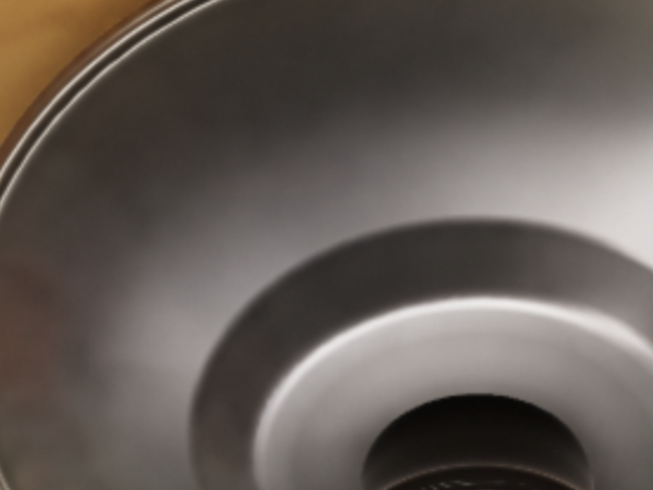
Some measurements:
Q1. Camera distance of the spot at (x=333, y=142) in cm? No need to be exact.
A1. Close to 11 centimetres.

Q2. Length of the straight line joining the spot at (x=57, y=366) and the silver lid at pixel (x=446, y=338) in cm? No need to be exact.
A2. 4 centimetres

Q3. The spot at (x=621, y=90) is how far from the spot at (x=333, y=142) in cm? No need to be exact.
A3. Around 2 centimetres.

Q4. Is the separation between the silver lid at pixel (x=446, y=338) and the camera under 5 centimetres?
A4. no

